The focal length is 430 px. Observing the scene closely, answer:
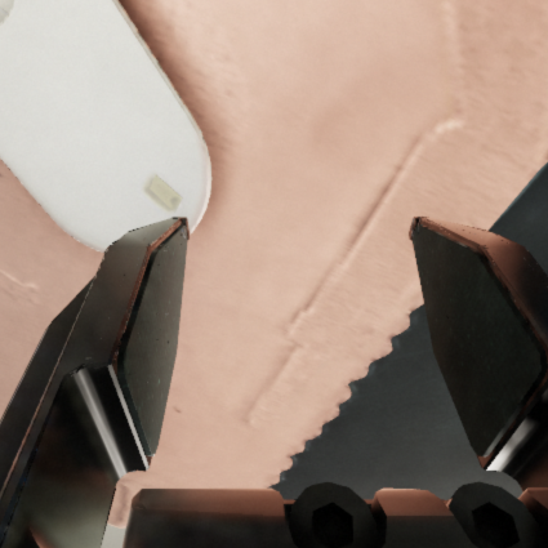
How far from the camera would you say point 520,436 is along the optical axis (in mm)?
67

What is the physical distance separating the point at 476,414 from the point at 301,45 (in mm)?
101

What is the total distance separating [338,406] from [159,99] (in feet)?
0.436

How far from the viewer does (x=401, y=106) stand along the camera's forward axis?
12.5 cm

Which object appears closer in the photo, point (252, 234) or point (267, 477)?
point (252, 234)

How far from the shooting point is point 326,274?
0.152 m

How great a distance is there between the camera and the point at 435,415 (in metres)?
0.180

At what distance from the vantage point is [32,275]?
16.4 cm

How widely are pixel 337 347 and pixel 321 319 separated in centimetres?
1.4

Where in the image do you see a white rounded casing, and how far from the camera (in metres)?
(114, 150), 0.128 metres

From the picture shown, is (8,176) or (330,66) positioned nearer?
(330,66)

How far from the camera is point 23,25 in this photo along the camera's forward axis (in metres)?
0.115

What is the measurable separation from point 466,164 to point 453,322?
0.067 m

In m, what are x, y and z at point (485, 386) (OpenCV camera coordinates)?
(0.034, 0.018, 0.071)

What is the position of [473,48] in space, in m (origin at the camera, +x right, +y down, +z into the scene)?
(0.052, -0.058, 0.117)

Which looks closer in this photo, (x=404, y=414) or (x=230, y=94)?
(x=230, y=94)

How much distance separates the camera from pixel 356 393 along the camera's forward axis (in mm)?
178

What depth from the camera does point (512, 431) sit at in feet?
0.216
